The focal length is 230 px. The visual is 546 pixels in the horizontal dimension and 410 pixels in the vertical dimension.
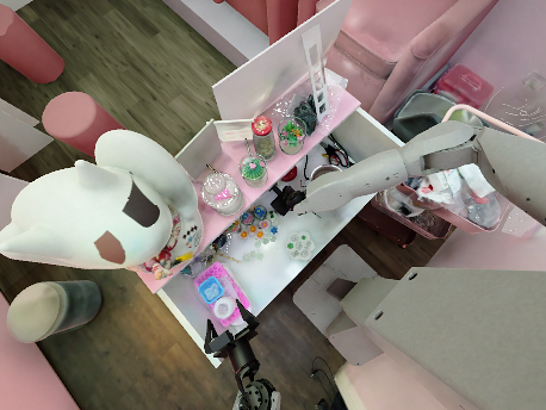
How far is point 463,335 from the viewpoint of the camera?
0.280 m

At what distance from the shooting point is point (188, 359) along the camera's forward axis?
154.2 centimetres

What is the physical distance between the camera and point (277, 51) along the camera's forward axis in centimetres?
54.5

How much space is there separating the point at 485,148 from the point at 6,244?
859 mm

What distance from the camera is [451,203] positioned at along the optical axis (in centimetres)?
87.3

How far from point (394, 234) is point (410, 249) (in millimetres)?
208

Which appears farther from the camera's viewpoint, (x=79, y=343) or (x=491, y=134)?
(x=79, y=343)

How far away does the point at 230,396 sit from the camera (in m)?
1.475

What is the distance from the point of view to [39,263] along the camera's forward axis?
1.755m

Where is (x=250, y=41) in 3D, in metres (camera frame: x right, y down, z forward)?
(-0.174, -1.324, 1.877)

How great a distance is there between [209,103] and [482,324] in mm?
2218

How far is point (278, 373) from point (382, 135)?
1.582 metres

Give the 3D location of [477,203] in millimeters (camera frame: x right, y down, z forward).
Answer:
(825, -6, 889)

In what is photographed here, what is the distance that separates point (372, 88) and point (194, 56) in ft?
5.509

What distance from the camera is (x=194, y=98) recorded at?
2.066 meters

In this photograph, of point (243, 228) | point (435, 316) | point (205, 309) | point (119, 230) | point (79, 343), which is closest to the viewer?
point (435, 316)

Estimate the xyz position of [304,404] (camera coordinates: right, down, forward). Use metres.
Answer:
(0.208, 1.299, 1.442)

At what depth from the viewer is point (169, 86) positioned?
2.109 meters

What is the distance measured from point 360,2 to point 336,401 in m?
2.402

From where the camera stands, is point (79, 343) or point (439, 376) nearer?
point (439, 376)

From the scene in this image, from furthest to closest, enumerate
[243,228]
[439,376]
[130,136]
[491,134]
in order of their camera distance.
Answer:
[243,228], [491,134], [130,136], [439,376]

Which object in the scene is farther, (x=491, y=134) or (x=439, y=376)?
(x=491, y=134)

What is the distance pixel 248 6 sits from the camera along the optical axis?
1803 mm
